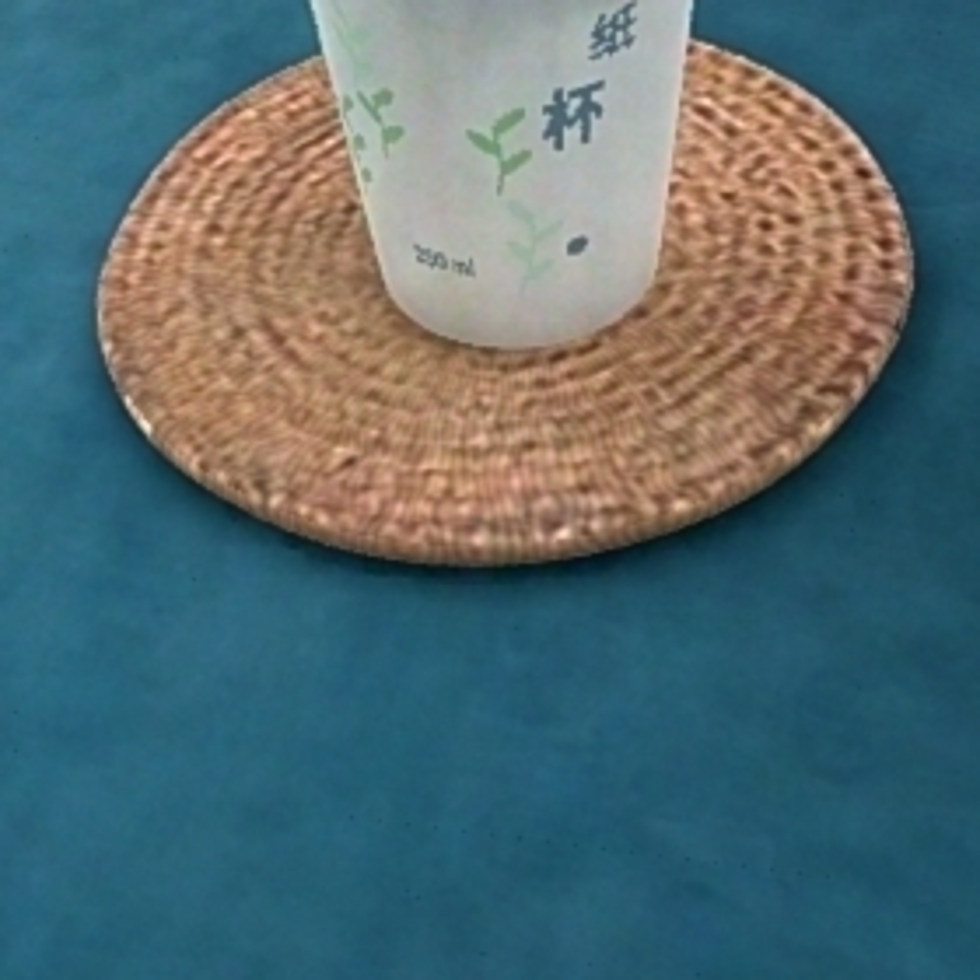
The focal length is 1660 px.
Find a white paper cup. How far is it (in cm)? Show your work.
Location: (523, 176)
Opposite edges: (311, 11), (681, 74)
Span in pixels = √((681 - 311)² + (74 - 11)²) = 375 px
Actual span ≈ 6.1 cm
Distance from the camera = focal length · actual span / span in pixels = 1660 · 6.1 / 375 = 27.0 cm
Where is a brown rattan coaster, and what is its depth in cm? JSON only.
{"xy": [628, 428], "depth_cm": 28.5}
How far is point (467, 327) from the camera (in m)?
0.30
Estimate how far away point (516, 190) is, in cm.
27.0
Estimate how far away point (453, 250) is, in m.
0.28
